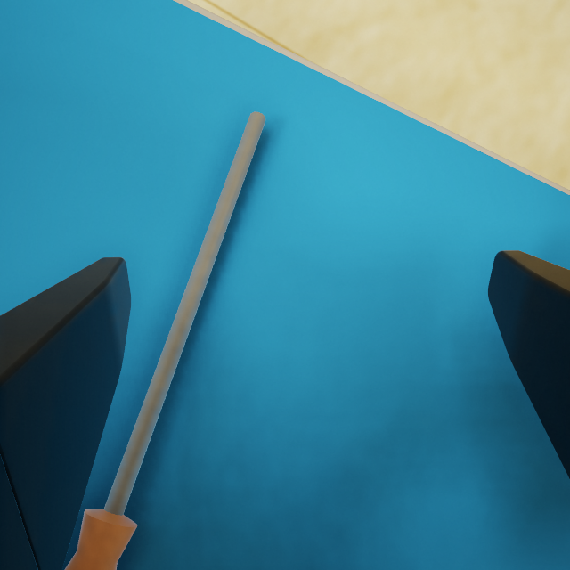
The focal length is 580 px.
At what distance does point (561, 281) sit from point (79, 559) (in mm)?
108

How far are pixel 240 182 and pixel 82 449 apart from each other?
8.1 centimetres

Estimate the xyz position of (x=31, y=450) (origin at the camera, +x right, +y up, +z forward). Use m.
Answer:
(-0.031, -0.020, 0.072)

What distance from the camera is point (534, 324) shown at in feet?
0.33

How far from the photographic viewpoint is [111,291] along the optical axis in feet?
0.32

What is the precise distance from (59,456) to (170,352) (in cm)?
5.6

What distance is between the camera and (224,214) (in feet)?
0.47

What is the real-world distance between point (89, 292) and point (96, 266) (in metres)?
0.01

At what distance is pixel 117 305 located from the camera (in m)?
0.10

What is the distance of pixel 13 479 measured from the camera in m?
0.07

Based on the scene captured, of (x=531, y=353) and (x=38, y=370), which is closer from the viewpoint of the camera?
(x=38, y=370)

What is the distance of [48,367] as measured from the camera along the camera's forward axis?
76 millimetres

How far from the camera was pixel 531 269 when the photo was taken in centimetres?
10.1

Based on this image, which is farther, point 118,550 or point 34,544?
point 118,550

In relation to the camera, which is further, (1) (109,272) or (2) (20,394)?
(1) (109,272)

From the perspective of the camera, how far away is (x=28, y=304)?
0.281 feet

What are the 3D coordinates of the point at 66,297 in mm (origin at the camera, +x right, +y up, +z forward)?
(-33, -2, 88)
